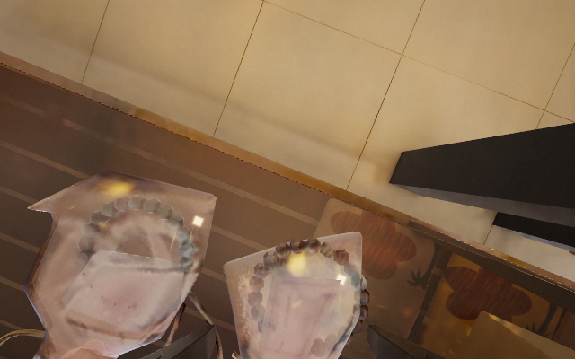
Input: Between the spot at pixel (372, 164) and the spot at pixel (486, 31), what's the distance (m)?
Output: Close to 0.690 m.
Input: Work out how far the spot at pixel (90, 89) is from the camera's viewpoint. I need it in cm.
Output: The spot at pixel (90, 89) sits about 45.2 cm away.
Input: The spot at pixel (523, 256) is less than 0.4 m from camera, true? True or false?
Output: False
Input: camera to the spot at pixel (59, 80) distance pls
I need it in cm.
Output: 45.3 cm or so.
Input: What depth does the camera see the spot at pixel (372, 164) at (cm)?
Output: About 94.3 cm.
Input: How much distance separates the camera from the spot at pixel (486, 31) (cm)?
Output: 90.6 cm, roughly.
